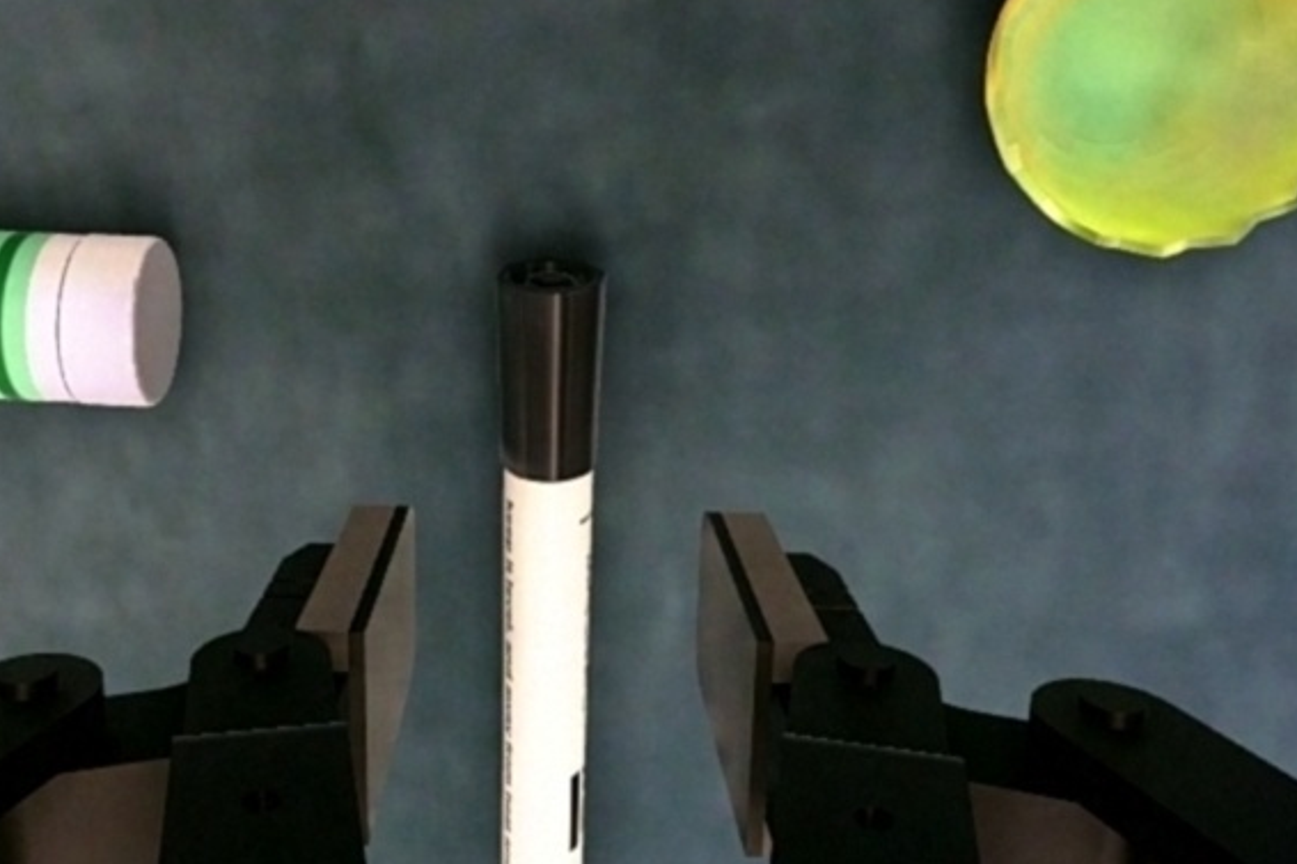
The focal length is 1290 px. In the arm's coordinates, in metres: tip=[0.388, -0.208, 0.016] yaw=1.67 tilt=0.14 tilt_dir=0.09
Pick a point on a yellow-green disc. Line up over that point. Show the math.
Yellow-green disc: at (1197, 88)
Where the gripper would land: (556, 440)
Gap right in the image ≈ 0.089 m
Gap up in the image ≈ 0.050 m
Image right, in the arm's axes = (cos(yaw), sin(yaw)) = (cos(1.67), sin(1.67)) = (-0.099, 0.995)
Image up, in the arm's axes = (-sin(yaw), cos(yaw)) = (-0.995, -0.099)
Move = gap right × image right + gap up × image up = 0.089 × (-0.099, 0.995) + 0.050 × (-0.995, -0.099) = (-0.059, 0.084) m
Goal = tip + move = (0.388, -0.208) + (-0.059, 0.084) = (0.329, -0.124) m
Length of the move = √((-0.059)² + 0.084²) = 0.103 m
Already lined up (within 0.02 m)? 0.103 ≥ 0.02, so no
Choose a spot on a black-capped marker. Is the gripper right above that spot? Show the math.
Black-capped marker: at (537, 837)
Where the gripper would land: (556, 440)
Gap right in the image ≈ -0.002 m
Gap up in the image ≈ -0.075 m
Image right, in the arm's axes = (cos(yaw), sin(yaw)) = (cos(1.67), sin(1.67)) = (-0.099, 0.995)
Image up, in the arm's axes = (-sin(yaw), cos(yaw)) = (-0.995, -0.099)
Move = gap right × image right + gap up × image up = -0.002 × (-0.099, 0.995) + (-0.075) × (-0.995, -0.099) = (0.075, 0.005) m
Goal = tip + move = (0.388, -0.208) + (0.075, 0.005) = (0.463, -0.203) m
Length of the move = √(0.075² + 0.005²) = 0.075 m
Lined up (within 0.02 m)? 0.075 ≥ 0.02, so no
